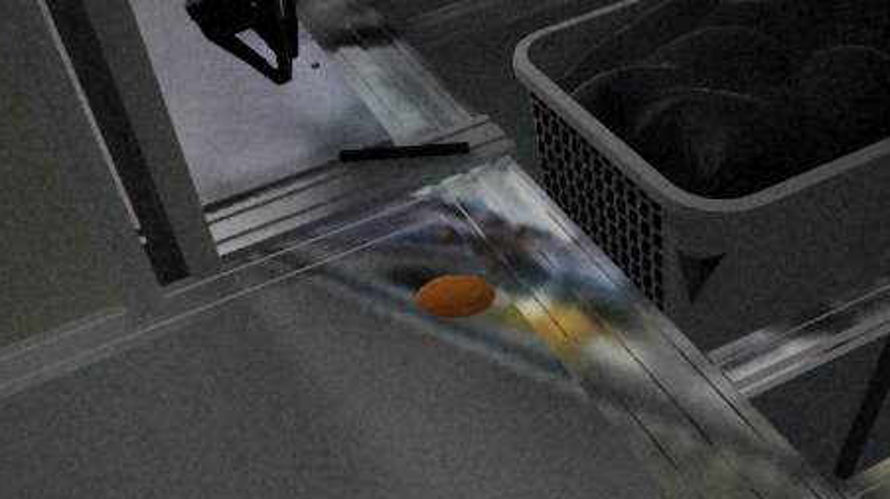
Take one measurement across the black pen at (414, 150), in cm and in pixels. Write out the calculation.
Real size ~ 11.9 cm
Endpoints: (339, 156), (469, 147)
Size in the image = sqrt((469 - 339)**2 + (156 - 147)**2) = 130 px
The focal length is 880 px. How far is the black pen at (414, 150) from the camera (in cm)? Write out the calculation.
Distance = focal length * real size / size in the image = 880 * 11.9 / 130 = 80.6 cm
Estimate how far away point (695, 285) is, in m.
0.827
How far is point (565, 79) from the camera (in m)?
0.988
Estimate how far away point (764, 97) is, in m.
0.833
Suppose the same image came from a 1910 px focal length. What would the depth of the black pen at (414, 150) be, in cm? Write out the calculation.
Distance = focal length * real size / size in the image = 1910 * 11.9 / 130 = 174.8 cm
